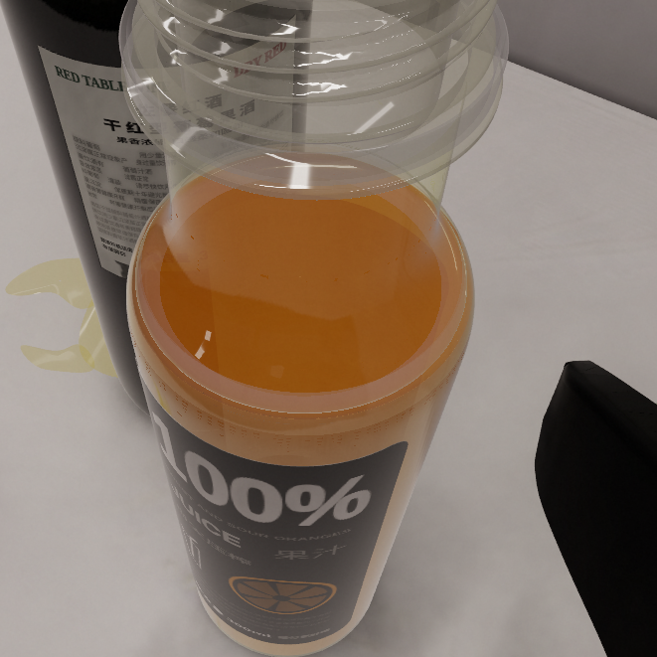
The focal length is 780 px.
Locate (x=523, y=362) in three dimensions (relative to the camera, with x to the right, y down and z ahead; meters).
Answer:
(0.066, 0.012, 0.272)

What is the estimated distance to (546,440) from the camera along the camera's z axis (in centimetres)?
12.4

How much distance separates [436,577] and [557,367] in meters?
0.09

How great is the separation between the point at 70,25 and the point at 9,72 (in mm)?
248

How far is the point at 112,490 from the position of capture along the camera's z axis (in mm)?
234

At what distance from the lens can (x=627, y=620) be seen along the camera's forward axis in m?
0.10

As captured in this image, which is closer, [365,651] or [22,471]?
[365,651]

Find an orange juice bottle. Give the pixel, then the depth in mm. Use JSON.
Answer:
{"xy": [292, 422], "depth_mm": 102}

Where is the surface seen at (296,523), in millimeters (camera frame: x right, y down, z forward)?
(-5, 32, 128)

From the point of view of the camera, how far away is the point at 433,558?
0.23 metres

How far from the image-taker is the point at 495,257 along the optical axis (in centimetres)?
29.9

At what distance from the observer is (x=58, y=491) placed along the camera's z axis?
233mm

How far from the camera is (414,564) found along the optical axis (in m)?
0.23

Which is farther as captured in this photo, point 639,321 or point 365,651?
point 639,321

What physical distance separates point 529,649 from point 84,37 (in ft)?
0.62

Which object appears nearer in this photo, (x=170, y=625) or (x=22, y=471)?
(x=170, y=625)

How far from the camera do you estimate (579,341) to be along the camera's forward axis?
10.97 inches

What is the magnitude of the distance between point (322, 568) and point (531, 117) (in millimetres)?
256
